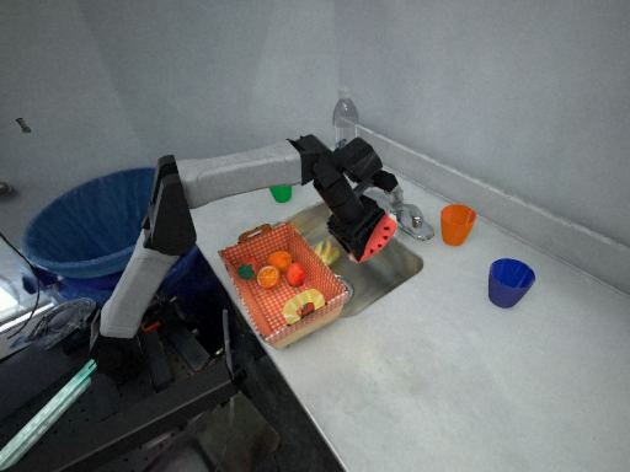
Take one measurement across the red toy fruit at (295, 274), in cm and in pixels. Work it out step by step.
True span ≈ 5.6 cm
Edge pixels: (295, 262), (295, 287)
Apparent span = 287 − 262 = 25 px
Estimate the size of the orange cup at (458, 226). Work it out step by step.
True span ≈ 9.9 cm
Edge pixels: (458, 204), (458, 245)
Apparent span = 245 − 204 = 41 px
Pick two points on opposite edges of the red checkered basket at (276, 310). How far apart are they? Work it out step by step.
True span ≈ 18.0 cm
Edge pixels: (242, 301), (322, 258)
Apparent span = √((322 − 242)² + (301 − 258)²) = 91 px
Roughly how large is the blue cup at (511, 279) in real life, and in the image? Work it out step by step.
True span ≈ 9.3 cm
Edge pixels: (511, 259), (511, 306)
Apparent span = 306 − 259 = 47 px
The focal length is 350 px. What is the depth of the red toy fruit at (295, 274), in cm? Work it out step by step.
Distance from the camera = focal length × true span ÷ apparent span = 350 × 5.6 ÷ 25 = 78.4 cm
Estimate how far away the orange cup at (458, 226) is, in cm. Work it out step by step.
Distance from the camera = focal length × true span ÷ apparent span = 350 × 9.9 ÷ 41 = 84.5 cm
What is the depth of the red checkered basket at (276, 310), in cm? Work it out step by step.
Distance from the camera = focal length × true span ÷ apparent span = 350 × 18.0 ÷ 91 = 69.2 cm
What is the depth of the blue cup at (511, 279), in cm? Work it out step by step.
Distance from the camera = focal length × true span ÷ apparent span = 350 × 9.3 ÷ 47 = 69.3 cm
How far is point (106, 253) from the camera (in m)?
1.45
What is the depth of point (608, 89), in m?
0.58
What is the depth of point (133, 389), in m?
0.66
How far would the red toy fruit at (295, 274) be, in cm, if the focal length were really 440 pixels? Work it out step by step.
Distance from the camera = focal length × true span ÷ apparent span = 440 × 5.6 ÷ 25 = 98.6 cm
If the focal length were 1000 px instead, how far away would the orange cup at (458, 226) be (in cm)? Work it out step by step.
Distance from the camera = focal length × true span ÷ apparent span = 1000 × 9.9 ÷ 41 = 241.5 cm
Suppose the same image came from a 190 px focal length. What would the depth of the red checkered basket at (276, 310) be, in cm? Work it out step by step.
Distance from the camera = focal length × true span ÷ apparent span = 190 × 18.0 ÷ 91 = 37.6 cm
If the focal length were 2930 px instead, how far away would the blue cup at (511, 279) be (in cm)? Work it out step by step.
Distance from the camera = focal length × true span ÷ apparent span = 2930 × 9.3 ÷ 47 = 579.8 cm
